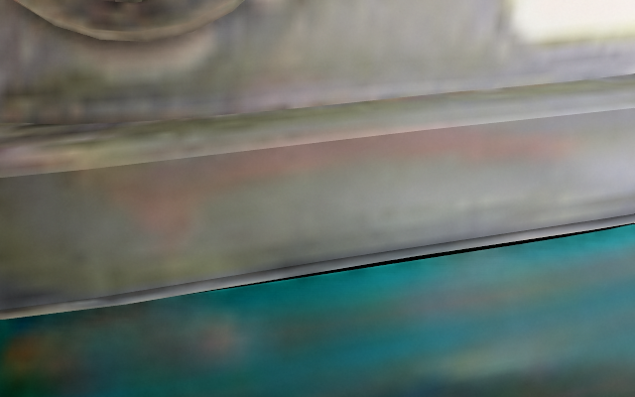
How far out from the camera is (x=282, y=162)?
0.093 ft

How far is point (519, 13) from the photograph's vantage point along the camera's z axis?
0.103 ft

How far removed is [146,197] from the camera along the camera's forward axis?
0.03 meters

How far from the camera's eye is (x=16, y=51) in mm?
29

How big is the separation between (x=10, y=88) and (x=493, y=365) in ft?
0.10

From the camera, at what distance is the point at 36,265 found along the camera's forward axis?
2.7 cm

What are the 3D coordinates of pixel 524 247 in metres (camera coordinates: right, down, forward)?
(0.013, 0.003, 0.036)

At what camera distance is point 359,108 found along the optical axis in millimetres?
30

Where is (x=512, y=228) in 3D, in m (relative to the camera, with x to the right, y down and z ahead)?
(0.011, 0.002, 0.032)

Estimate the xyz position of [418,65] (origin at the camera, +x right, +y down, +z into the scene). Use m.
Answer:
(0.005, -0.007, 0.031)

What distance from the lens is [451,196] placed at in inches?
1.21

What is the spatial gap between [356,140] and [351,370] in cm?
1.4

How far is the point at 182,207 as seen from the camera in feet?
0.09

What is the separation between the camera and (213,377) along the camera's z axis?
0.03 metres

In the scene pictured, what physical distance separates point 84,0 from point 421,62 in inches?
0.67
